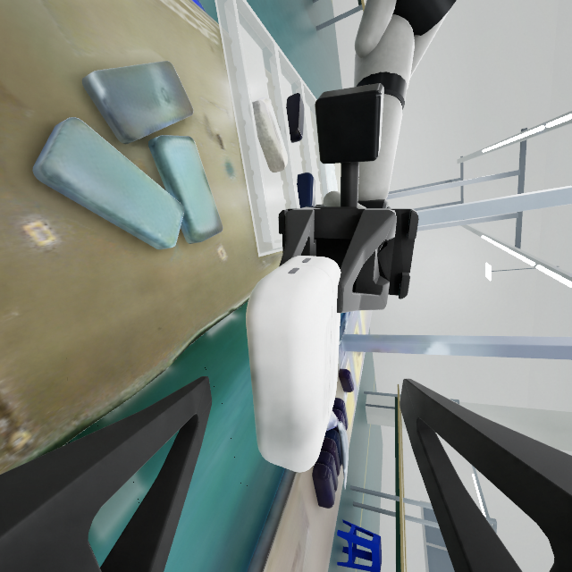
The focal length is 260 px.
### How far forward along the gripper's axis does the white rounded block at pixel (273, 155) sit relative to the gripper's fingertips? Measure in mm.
324

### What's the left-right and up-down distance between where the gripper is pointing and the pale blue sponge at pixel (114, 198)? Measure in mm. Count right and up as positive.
-116, +74

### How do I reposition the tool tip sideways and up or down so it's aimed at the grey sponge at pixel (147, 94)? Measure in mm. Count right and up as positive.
-114, +145

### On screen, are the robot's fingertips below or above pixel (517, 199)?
below

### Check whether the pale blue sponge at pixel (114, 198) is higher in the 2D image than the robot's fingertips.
yes

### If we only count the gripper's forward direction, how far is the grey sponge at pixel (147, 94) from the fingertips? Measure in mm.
132

